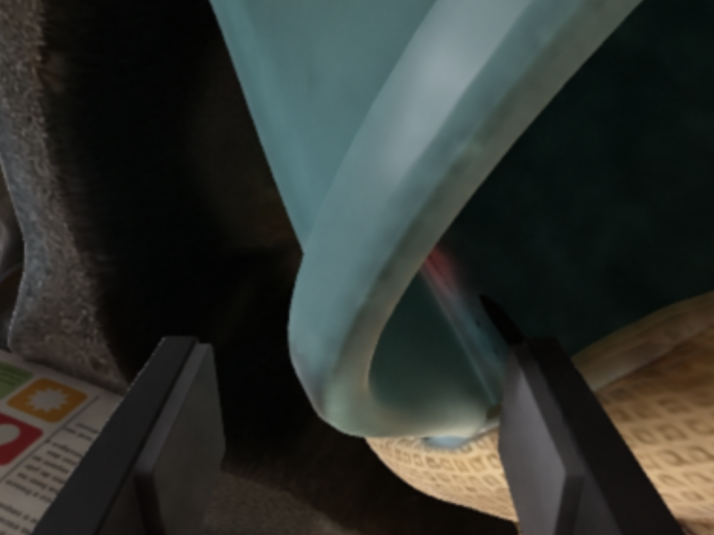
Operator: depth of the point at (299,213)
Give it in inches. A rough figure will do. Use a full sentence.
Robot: The camera is separated from the point at (299,213) by 5 in.
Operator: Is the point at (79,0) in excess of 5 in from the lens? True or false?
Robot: True.
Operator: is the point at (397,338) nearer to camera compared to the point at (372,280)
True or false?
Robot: False.
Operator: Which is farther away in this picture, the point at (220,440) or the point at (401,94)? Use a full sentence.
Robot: Of the point at (220,440) and the point at (401,94), the camera is farther from the point at (220,440).
